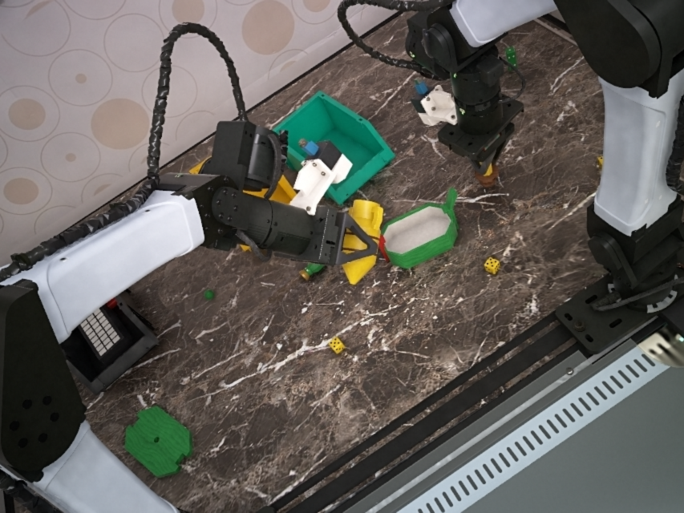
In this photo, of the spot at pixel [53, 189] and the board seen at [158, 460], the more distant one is the spot at pixel [53, 189].
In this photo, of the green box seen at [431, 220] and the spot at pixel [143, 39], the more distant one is the spot at pixel [143, 39].
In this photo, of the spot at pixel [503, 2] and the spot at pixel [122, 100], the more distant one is the spot at pixel [122, 100].
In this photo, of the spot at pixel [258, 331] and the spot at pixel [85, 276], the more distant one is the spot at pixel [258, 331].
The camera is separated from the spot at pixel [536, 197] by 84.8 centimetres.
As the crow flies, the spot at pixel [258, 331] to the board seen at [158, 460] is 22.0 centimetres.
